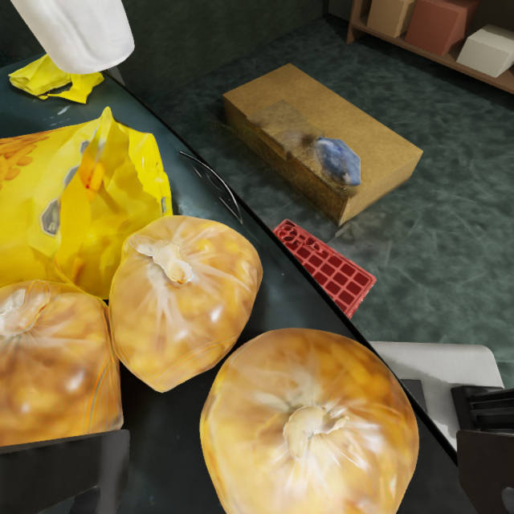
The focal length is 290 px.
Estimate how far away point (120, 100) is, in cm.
54.4
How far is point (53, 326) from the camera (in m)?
0.221
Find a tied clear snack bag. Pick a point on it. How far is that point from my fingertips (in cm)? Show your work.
Where the fingertips would meet: at (292, 455), depth: about 8.0 cm
Tied clear snack bag: at (165, 317), depth: about 22.2 cm
Ahead = object depth - fingertip depth = 22.2 - 8.0 = 14.2 cm
Right of the fingertips: about -7.8 cm
Down from the fingertips: about -0.9 cm
Straight-line distance = sqrt(ahead^2 + right^2 + down^2) = sqrt(14.2^2 + (-7.8)^2 + (-0.9)^2) = 16.2 cm
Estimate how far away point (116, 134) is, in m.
0.376
